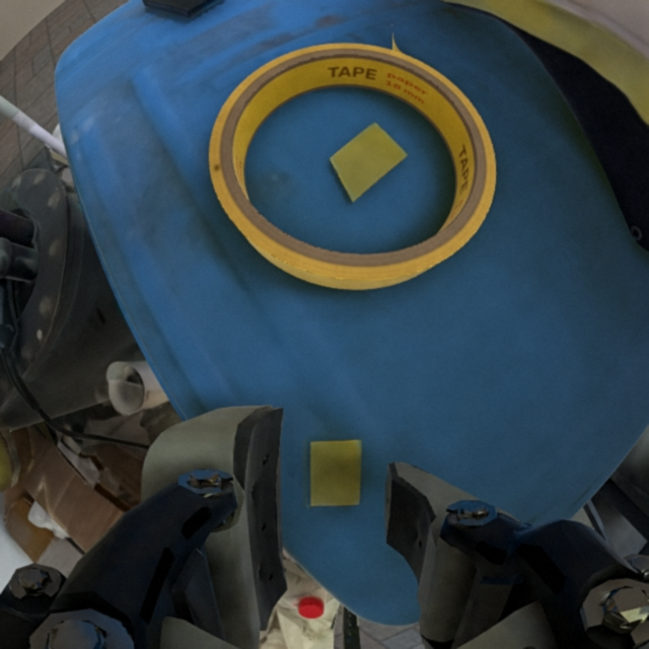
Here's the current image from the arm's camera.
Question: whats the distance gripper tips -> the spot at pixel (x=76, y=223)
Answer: 31.0 cm away.

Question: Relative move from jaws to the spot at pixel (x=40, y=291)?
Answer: That's 27.8 cm to the left, 8.2 cm up and 12.9 cm forward.

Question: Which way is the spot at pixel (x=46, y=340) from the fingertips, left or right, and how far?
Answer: 26.8 cm to the left.

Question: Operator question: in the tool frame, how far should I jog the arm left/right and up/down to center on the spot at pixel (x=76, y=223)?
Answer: The in-plane displacement from the gripper axis to the spot at pixel (x=76, y=223) amounts to 23.8 cm to the left and 14.6 cm up.

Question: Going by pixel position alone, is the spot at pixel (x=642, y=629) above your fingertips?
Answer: No.

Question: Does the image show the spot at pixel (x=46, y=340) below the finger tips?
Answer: No.

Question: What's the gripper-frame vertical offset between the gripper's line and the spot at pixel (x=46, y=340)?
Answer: A correction of 3.5 cm up.

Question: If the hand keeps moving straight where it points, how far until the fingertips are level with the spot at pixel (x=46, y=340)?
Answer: Close to 13.1 cm.

